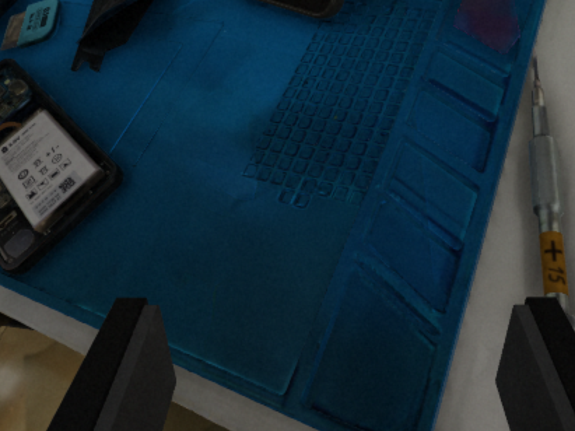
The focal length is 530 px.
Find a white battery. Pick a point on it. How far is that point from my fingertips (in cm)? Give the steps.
Where the fingertips would meet: pixel (336, 343), depth ≈ 12.3 cm
White battery: pixel (37, 167), depth ≈ 27.5 cm
Forward = object depth - fingertip depth = 27.5 - 12.3 = 15.2 cm
Right of the fingertips ≈ -15.4 cm
Down from the fingertips ≈ -3.8 cm
Total distance = sqrt(forward^2 + right^2 + down^2) = sqrt(15.2^2 + (-15.4)^2 + (-3.8)^2) = 22.0 cm
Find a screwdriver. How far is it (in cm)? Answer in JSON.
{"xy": [542, 154], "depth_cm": 21.0}
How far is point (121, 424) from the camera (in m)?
0.095
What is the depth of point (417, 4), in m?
0.284
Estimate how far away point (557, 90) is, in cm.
23.7
